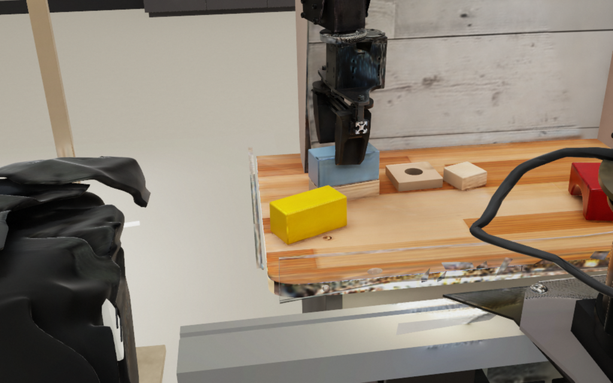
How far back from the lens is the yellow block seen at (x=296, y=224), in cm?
~52.0cm
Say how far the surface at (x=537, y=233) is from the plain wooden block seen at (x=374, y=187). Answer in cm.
~15.0cm
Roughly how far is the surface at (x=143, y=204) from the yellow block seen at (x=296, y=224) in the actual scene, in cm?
~14.0cm
